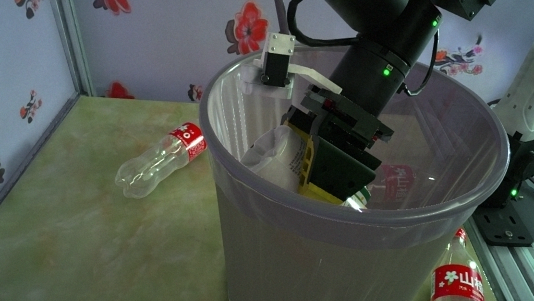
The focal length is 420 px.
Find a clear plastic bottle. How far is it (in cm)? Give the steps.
Location: (147, 173)
Opposite edges: (153, 146), (171, 172)
Apparent size = √((171 − 153)² + (172 − 146)²) = 32 px
Physical size ≈ 5.1 cm
Distance from the camera = focal length × physical size / apparent size = 420 × 5.1 / 32 = 66.9 cm
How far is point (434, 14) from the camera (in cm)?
34.2
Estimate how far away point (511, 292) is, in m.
0.565
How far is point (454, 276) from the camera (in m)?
0.501
